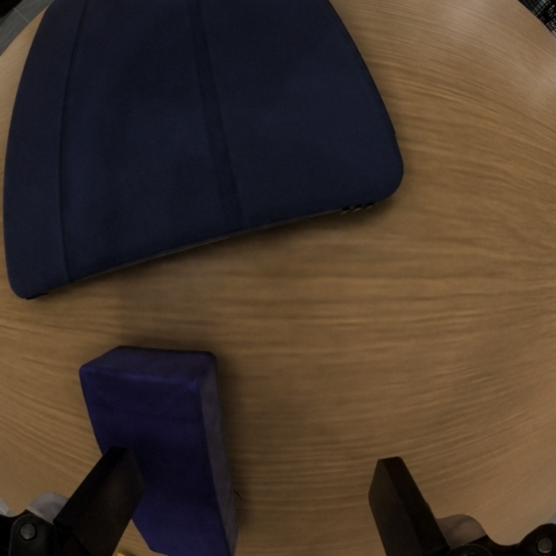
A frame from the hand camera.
Q: Find the distance between the tablet case at 261,104 and the camera. Answer in a sentence.
A: It's 8.4cm away.
Q: Find the distance between the surface at 361,94 and the camera. Answer in a sentence.
A: It's 8.3cm away.
Q: Find the distance between the surface at 499,219 and the camera. Answer in a sentence.
A: It's 10.0cm away.
Q: Find the distance between the surface at 151,509 and the camera. Answer in a sentence.
A: It's 7.8cm away.
Q: Find the distance between the surface at 440,133 and the camera. Answer in a sentence.
A: It's 9.8cm away.
Q: Find the distance between the surface at 305,105 and the camera. Answer in a sentence.
A: It's 8.4cm away.
